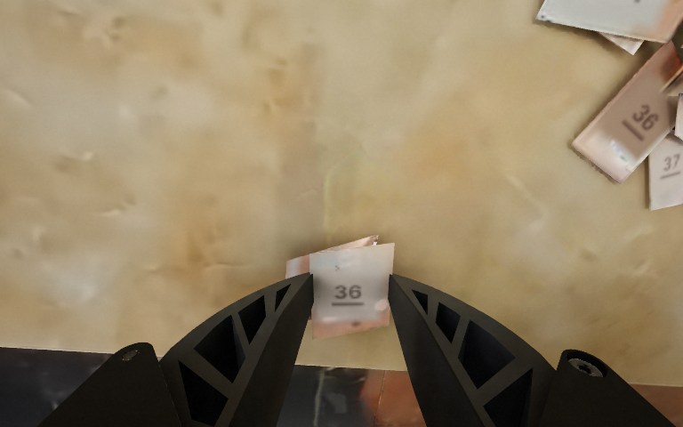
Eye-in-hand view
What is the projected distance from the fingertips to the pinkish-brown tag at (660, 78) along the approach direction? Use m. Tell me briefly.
0.028 m.
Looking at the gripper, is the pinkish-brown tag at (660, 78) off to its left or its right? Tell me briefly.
The pinkish-brown tag at (660, 78)? right.
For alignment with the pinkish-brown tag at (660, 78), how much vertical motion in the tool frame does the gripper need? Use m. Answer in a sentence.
Jog 0.088 m up.
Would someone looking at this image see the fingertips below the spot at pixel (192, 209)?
Yes.
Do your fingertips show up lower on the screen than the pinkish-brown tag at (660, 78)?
Yes.
